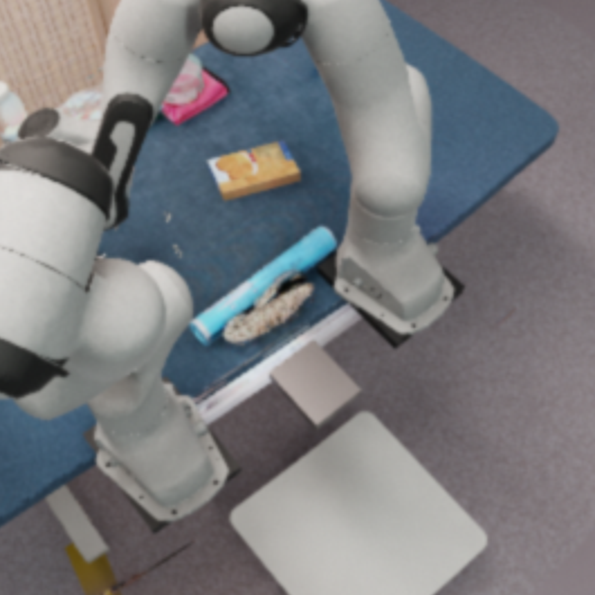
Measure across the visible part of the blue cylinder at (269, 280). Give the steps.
Actual size ~ 30.1 cm
Edges: (195, 336), (331, 234)
Size in the image = sqrt((331 - 195)**2 + (336 - 234)**2) = 170 px
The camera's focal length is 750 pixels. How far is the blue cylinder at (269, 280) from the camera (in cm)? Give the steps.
Distance from the camera = focal length * actual size / size in the image = 750 * 30.1 / 170 = 132.8 cm
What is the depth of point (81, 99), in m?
1.590
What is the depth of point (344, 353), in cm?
204.0
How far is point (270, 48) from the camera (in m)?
0.823
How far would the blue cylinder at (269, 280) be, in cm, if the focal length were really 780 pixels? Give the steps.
Distance from the camera = focal length * actual size / size in the image = 780 * 30.1 / 170 = 138.1 cm
